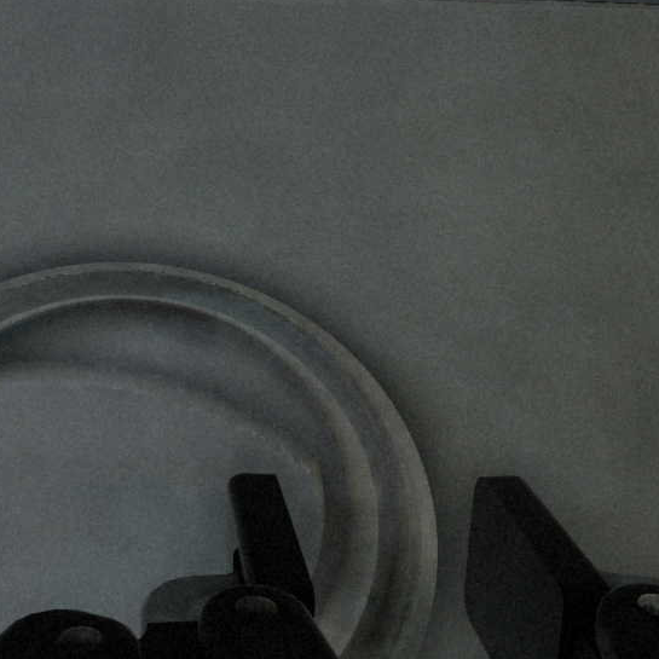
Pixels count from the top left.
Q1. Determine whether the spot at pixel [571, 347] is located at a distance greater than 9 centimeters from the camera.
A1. yes

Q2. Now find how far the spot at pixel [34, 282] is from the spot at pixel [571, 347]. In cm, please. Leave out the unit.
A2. 8.5

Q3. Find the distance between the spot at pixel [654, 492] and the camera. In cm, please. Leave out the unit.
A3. 20.4

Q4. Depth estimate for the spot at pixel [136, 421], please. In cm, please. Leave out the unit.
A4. 18.2

